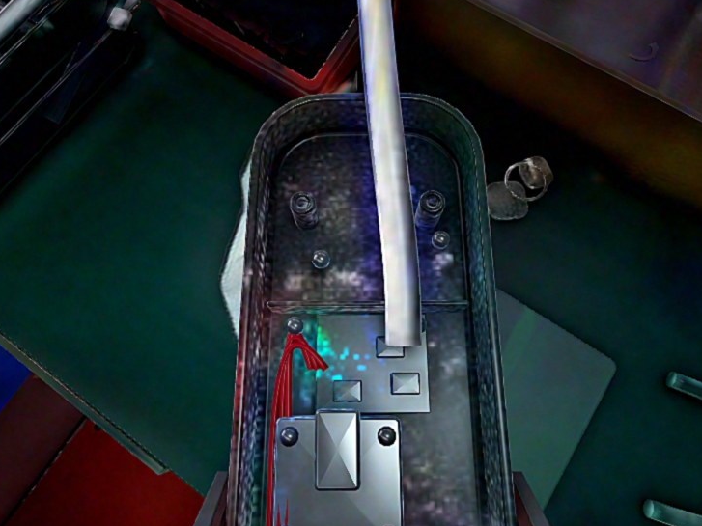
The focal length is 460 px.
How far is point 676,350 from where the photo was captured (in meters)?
0.25

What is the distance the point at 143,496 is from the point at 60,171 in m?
0.57

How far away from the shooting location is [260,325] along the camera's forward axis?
0.14 m

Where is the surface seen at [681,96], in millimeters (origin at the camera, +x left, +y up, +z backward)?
(-186, 93, -256)

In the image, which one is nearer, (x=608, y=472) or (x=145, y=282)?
(x=608, y=472)

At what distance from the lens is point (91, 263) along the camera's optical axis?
269mm

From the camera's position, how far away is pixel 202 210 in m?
0.28

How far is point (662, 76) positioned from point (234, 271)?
0.27 metres

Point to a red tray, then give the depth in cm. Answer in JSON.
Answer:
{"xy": [260, 62], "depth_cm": 26.9}

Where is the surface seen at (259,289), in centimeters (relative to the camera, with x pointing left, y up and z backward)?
(2.8, -0.8, -13.9)

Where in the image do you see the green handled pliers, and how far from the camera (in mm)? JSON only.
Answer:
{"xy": [654, 509], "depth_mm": 219}

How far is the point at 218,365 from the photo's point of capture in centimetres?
25.1

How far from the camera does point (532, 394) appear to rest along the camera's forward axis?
238mm

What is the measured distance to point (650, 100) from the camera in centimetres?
22.7

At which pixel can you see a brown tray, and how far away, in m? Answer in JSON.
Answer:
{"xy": [519, 58], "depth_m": 0.252}

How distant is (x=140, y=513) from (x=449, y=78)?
0.71m

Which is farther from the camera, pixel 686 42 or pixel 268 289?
pixel 686 42

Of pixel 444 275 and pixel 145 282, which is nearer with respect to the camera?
pixel 444 275

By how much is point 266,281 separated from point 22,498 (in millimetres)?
1078

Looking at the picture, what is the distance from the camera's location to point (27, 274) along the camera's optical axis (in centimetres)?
26.7
